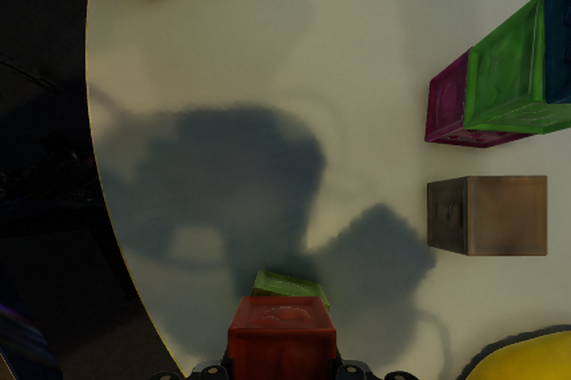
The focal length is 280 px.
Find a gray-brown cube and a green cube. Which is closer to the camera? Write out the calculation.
Gray-brown cube: pixel (506, 219), depth ~ 18.7 cm
Green cube: pixel (490, 98), depth ~ 16.4 cm
Comparison: 16.4 < 18.7
Closer to the camera: green cube
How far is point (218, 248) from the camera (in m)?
0.24
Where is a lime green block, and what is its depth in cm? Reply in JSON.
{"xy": [267, 282], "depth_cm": 21.7}
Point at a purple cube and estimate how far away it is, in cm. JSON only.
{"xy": [443, 114], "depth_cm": 21.6}
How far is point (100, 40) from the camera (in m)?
0.24
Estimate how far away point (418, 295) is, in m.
0.24
